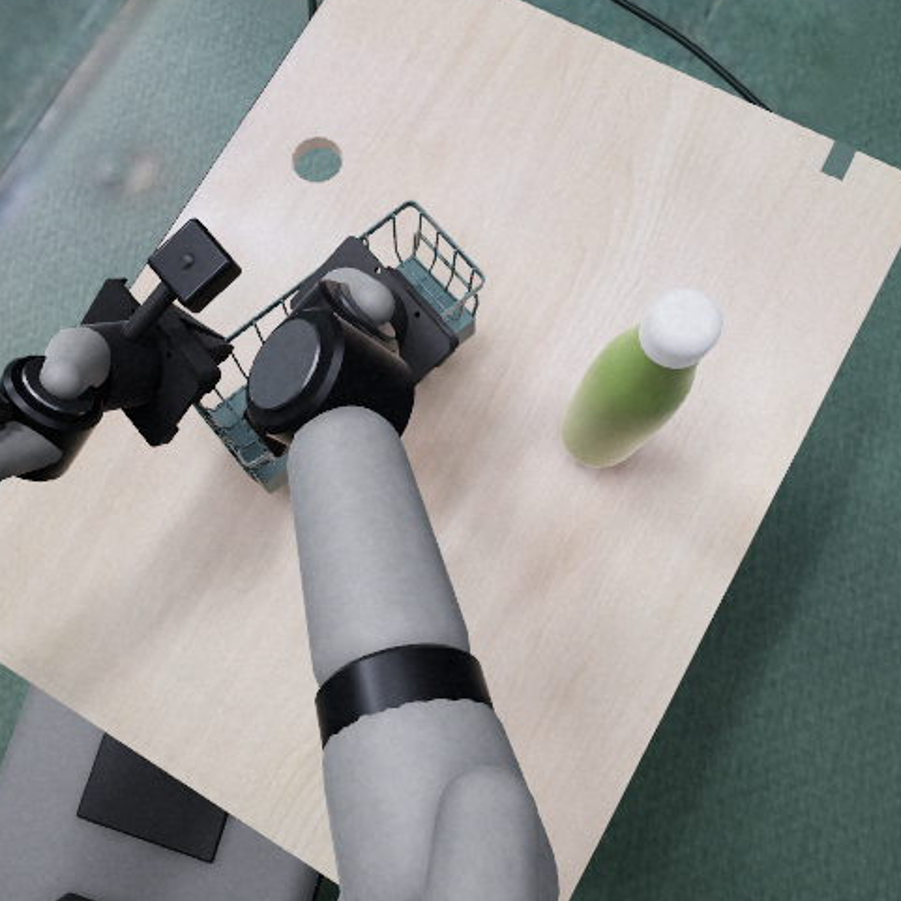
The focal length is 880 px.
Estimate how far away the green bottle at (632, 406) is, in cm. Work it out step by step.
Real size ≈ 6.7 cm
Edges: (584, 372), (661, 428)
Size in pixels = sqrt((661 - 584)^2 + (428 - 372)^2) = 95 px
Depth = focal length * real size / size in pixels = 880 * 6.7 / 95 = 62.1 cm
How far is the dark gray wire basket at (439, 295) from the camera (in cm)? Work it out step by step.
Real size ≈ 11.0 cm
Edges: (385, 217), (475, 312)
Size in pixels = sqrt((475 - 385)^2 + (312 - 217)^2) = 131 px
Depth = focal length * real size / size in pixels = 880 * 11.0 / 131 = 73.9 cm
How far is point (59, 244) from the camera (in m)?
1.612
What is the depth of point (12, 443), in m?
0.462
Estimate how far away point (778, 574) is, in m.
1.405
